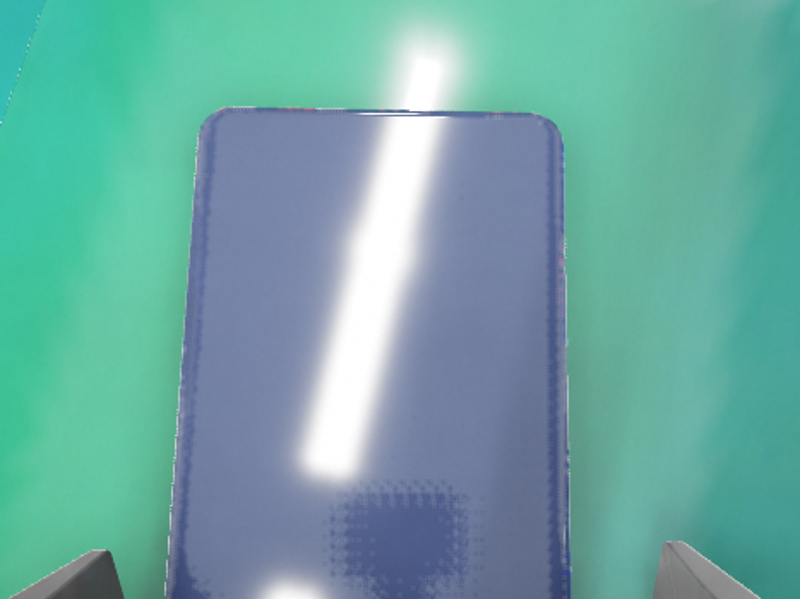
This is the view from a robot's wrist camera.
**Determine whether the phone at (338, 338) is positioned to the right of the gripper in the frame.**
No.

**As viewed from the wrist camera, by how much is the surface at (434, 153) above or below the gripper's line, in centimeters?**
Up by 5.5 cm.

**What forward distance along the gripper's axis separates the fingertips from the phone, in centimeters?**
3.5 cm.

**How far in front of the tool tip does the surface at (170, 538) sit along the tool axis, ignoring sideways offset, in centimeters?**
1.2 cm.

